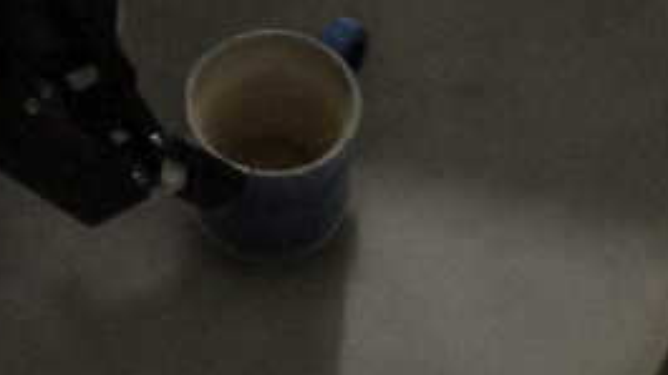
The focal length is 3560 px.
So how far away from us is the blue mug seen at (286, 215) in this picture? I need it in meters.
1.25
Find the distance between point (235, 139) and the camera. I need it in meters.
1.30
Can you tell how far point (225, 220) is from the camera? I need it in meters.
1.26
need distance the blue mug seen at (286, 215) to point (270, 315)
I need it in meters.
0.04
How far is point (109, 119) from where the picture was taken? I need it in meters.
1.19
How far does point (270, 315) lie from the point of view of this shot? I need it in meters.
1.28
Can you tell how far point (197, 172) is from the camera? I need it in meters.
1.22
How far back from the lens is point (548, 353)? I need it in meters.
1.27
